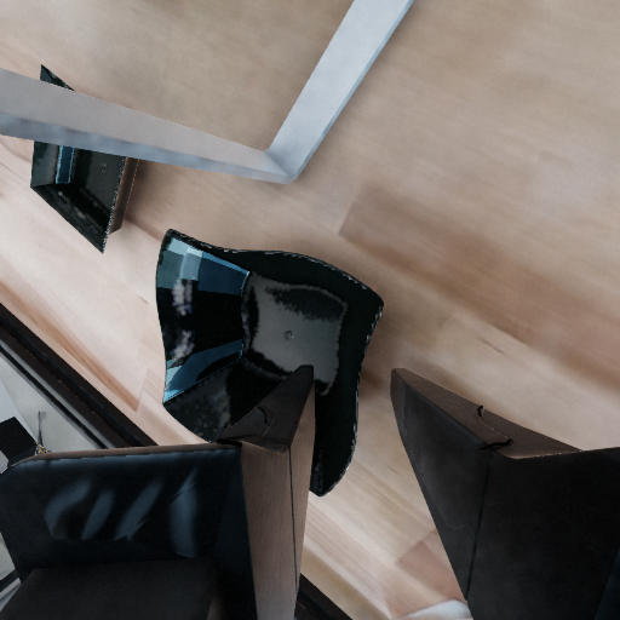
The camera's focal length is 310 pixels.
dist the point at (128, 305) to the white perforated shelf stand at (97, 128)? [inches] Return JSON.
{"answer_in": 6.1}
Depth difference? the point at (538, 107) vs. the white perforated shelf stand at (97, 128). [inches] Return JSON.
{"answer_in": 1.3}
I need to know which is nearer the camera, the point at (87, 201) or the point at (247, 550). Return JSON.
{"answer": "point at (247, 550)"}
